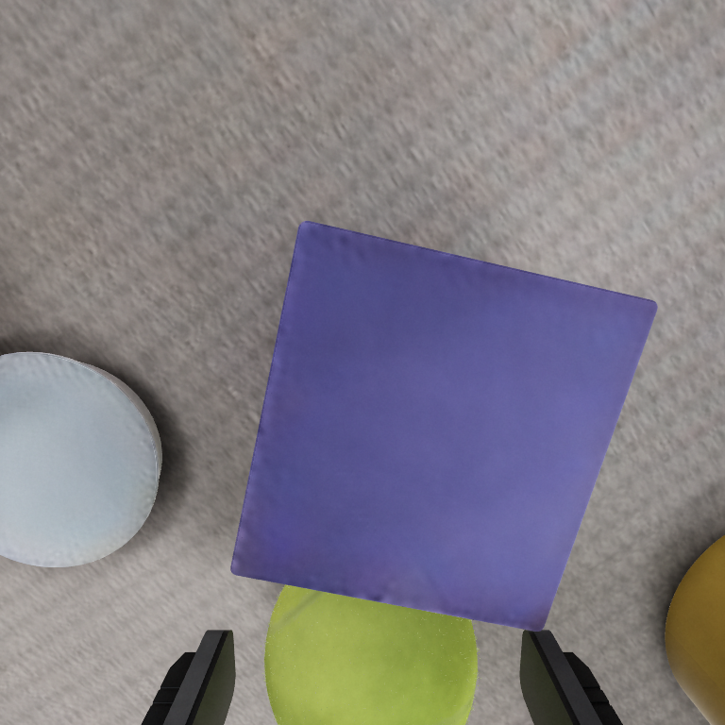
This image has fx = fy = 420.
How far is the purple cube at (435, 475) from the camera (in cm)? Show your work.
True size ~ 7.3 cm
Endpoints: (409, 607), (479, 259)
Size in pixels = sqrt((479 - 409)**2 + (607 - 259)**2) = 355 px
Distance from the camera = focal length * true size / size in pixels = 420 * 7.3 / 355 = 8.6 cm
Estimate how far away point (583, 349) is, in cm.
7.9
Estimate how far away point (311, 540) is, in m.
0.087
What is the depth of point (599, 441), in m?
0.083
